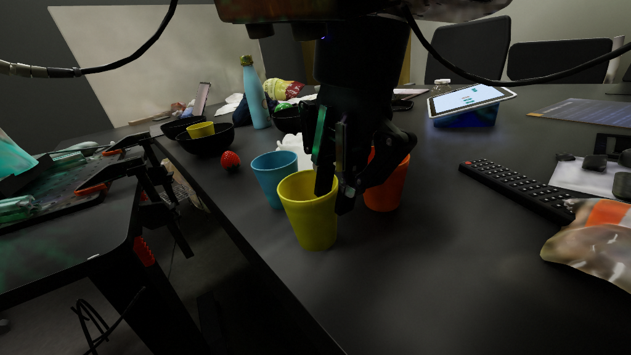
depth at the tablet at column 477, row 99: 62.4 cm
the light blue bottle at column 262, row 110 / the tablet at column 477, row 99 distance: 68.3 cm
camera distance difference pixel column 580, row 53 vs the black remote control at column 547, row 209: 68.1 cm
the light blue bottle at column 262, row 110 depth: 87.5 cm
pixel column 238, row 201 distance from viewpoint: 45.6 cm
